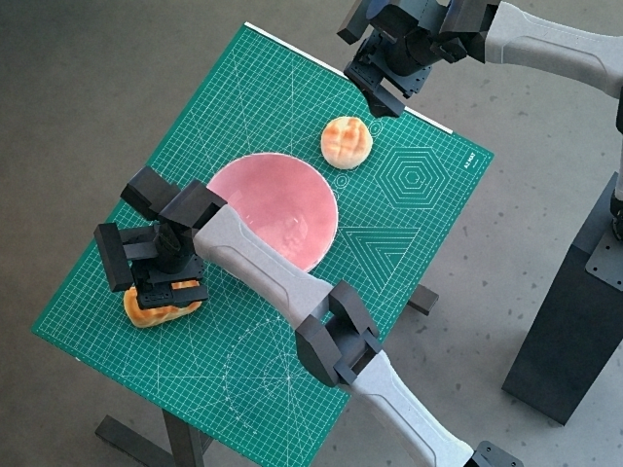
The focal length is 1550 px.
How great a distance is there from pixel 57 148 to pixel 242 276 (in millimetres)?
1318

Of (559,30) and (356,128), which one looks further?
(356,128)

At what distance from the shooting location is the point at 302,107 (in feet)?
7.869

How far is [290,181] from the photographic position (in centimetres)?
229.9

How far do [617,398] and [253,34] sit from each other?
42.61 inches

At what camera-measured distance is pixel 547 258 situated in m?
3.100

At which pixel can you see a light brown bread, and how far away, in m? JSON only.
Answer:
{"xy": [348, 133], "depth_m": 2.329}

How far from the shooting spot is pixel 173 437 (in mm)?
2533

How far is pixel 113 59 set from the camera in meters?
3.245

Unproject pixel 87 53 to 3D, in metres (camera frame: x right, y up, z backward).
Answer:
(-0.469, 0.378, -3.249)

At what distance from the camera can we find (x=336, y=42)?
10.741 ft

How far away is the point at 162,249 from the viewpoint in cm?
206.1

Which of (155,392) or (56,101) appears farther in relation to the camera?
(56,101)

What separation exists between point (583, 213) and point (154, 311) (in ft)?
3.982

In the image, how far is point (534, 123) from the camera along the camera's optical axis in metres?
3.214

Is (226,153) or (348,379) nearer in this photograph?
(348,379)

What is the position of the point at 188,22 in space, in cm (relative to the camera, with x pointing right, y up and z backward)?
(-26.0, 44.6, -328.3)

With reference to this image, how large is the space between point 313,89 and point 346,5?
938 millimetres
